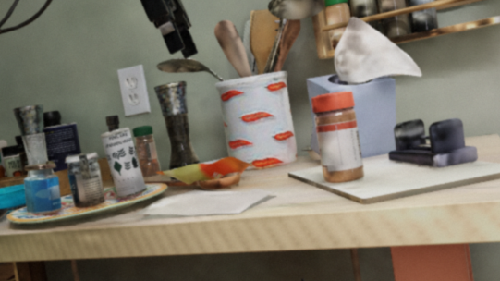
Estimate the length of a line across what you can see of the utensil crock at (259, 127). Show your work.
Real span ≈ 17.7 cm
Edge pixels: (250, 75), (267, 169)
Apparent span = √((267 - 250)² + (169 - 75)²) = 96 px
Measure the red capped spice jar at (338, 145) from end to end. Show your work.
Real span ≈ 9.5 cm
Edge pixels: (333, 110), (345, 181)
Apparent span = √((345 - 333)² + (181 - 110)²) = 72 px
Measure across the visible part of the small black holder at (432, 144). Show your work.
Real span ≈ 5.6 cm
Edge pixels: (432, 124), (433, 167)
Apparent span = √((433 - 432)² + (167 - 124)²) = 43 px
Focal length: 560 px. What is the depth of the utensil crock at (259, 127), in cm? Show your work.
Distance from the camera = focal length × real span / apparent span = 560 × 17.7 / 96 = 103.2 cm
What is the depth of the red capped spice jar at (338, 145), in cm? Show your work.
Distance from the camera = focal length × real span / apparent span = 560 × 9.5 / 72 = 73.9 cm
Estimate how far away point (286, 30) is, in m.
1.049
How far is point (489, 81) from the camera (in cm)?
100.3
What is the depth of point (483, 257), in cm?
104.6
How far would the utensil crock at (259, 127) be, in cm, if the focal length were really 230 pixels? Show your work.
Distance from the camera = focal length × real span / apparent span = 230 × 17.7 / 96 = 42.4 cm
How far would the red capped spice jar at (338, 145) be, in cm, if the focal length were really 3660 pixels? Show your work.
Distance from the camera = focal length × real span / apparent span = 3660 × 9.5 / 72 = 482.9 cm
